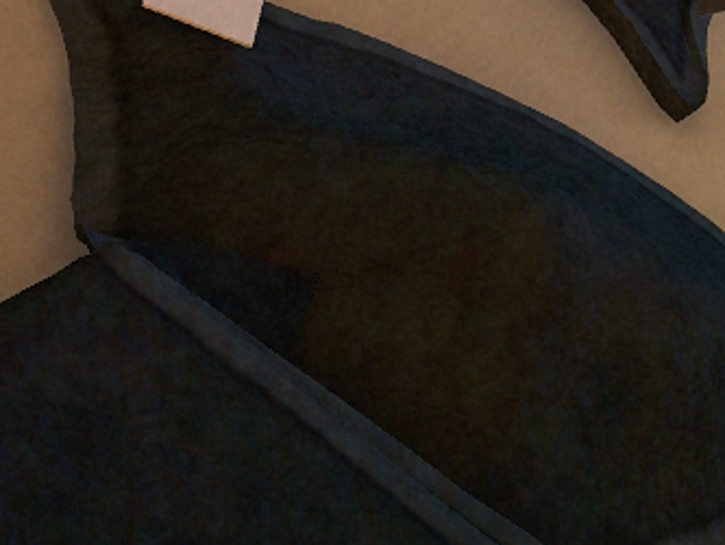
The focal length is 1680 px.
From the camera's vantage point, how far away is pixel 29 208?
1.436ft

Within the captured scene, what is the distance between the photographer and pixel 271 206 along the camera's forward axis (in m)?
0.426

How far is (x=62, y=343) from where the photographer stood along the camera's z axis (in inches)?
12.98

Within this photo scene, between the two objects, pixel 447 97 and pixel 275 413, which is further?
pixel 447 97

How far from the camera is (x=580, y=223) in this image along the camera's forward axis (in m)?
0.442

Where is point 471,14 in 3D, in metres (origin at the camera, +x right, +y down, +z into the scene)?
(0.038, -0.090, 0.586)

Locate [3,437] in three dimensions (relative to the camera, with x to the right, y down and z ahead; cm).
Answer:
(-6.6, 3.0, 30.9)

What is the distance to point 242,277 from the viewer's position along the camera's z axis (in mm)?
422

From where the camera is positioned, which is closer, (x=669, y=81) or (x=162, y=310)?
(x=162, y=310)

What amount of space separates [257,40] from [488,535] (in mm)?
194

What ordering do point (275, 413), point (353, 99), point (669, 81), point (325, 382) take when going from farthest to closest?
point (669, 81), point (353, 99), point (325, 382), point (275, 413)

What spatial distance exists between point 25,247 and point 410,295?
0.099 m

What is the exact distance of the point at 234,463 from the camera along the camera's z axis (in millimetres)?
331

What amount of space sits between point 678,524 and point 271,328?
132mm

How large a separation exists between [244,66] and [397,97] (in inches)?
2.45

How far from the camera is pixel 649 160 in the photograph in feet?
1.912

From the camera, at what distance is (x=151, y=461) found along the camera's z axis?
0.322 m

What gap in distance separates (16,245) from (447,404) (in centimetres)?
11.7

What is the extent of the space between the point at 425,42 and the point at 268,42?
0.267 feet

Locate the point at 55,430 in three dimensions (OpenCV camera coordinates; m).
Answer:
(-0.058, 0.030, 0.316)

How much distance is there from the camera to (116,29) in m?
0.480

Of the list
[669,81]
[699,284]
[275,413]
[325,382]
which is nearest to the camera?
[275,413]
